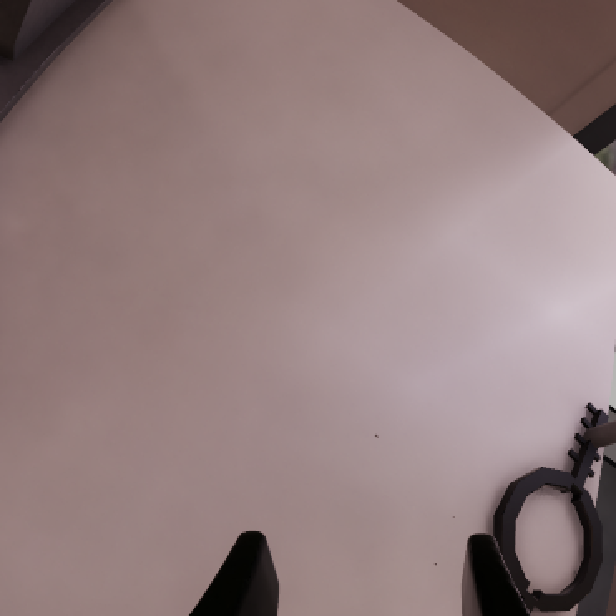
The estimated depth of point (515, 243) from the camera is 0.386 m.
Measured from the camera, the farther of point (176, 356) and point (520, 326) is point (520, 326).
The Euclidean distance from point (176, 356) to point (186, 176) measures 0.100 m.
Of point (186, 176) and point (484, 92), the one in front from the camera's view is point (186, 176).
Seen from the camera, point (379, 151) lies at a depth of 0.366 m.
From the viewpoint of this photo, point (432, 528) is 0.273 m away.
